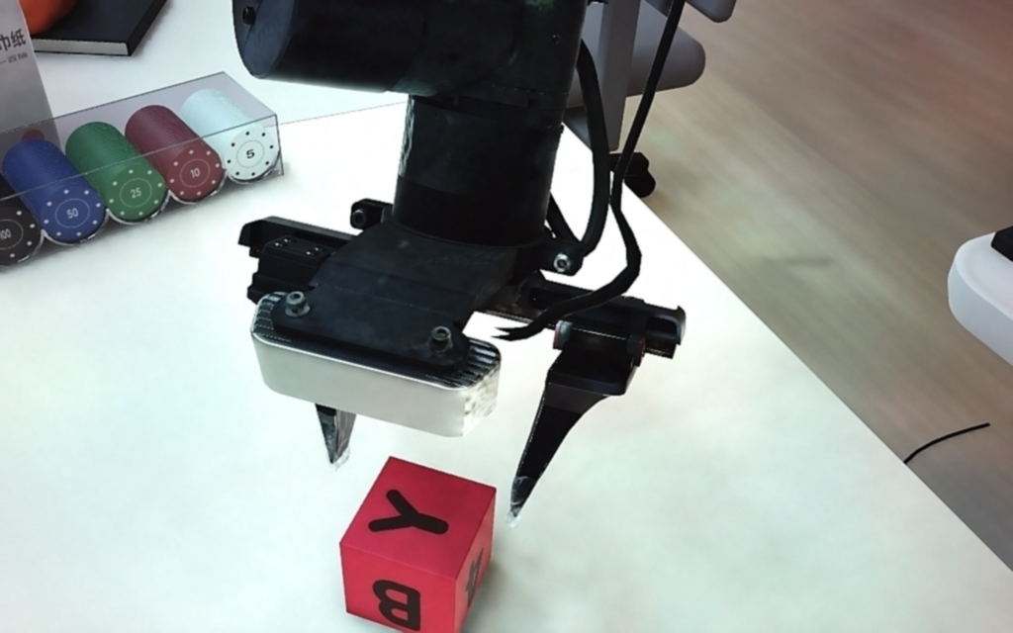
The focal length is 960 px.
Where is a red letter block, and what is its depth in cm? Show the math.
Pixel: (440, 553)
Opposite edges: (391, 627), (438, 470)
Apparent size = √((438 - 391)² + (627 - 470)²) = 164 px
True size ≈ 7.0 cm
Depth = focal length · true size / apparent size = 960 · 7.0 / 164 = 41.0 cm
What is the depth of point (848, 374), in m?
1.647
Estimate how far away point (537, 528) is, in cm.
45.8
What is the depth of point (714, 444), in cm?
50.5
